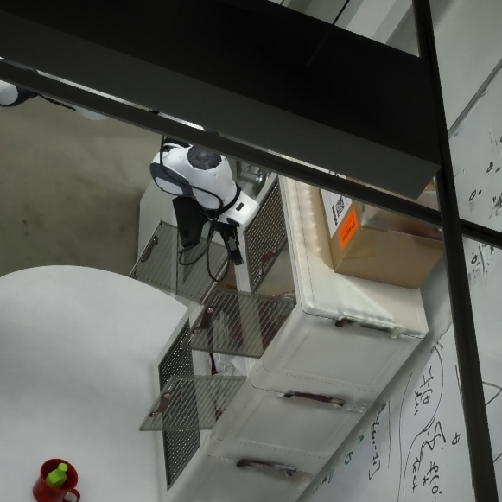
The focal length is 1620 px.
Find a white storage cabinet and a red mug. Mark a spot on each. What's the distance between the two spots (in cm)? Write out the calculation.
White storage cabinet: at (222, 468), depth ≈ 379.9 cm
Red mug: at (42, 492), depth ≈ 375.7 cm
Offset across the image ≈ 41.9 cm
Depth offset = 379.9 − 375.7 = 4.2 cm
Straight-line distance = √(offset across the image² + depth offset²) = √(41.9² + 4.2²) = 42.1 cm
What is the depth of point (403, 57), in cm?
186.4
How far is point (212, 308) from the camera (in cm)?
340.1
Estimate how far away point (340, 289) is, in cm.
346.8
